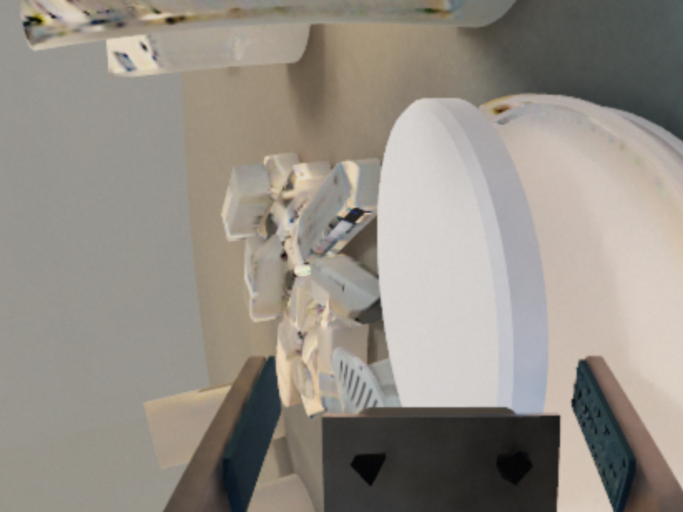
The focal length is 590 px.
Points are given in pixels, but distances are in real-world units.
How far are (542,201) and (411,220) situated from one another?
6.5 cm

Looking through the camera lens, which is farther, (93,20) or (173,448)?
(173,448)

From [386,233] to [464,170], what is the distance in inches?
4.65

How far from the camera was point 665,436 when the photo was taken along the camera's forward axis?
0.16 meters

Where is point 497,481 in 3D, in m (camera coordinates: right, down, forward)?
(0.017, 0.025, 0.061)

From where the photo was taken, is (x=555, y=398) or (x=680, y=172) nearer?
(x=680, y=172)

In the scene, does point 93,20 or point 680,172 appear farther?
point 93,20

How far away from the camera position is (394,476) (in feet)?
0.21

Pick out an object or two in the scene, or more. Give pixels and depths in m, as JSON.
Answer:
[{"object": "slotted oval disc", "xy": [361, 388], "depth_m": 0.350}, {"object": "round white cover", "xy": [454, 173], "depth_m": 0.195}]

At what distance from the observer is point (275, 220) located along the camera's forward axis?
49.1 cm

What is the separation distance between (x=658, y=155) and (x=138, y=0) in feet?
0.53

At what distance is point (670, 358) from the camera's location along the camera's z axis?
15.4 cm

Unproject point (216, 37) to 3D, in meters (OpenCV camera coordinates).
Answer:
(-0.093, -0.159, 0.408)

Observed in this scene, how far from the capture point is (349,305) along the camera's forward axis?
1.193ft

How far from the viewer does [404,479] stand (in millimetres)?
63

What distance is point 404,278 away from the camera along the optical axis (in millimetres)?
271

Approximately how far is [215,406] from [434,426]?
696 mm

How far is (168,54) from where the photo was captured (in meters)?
0.40
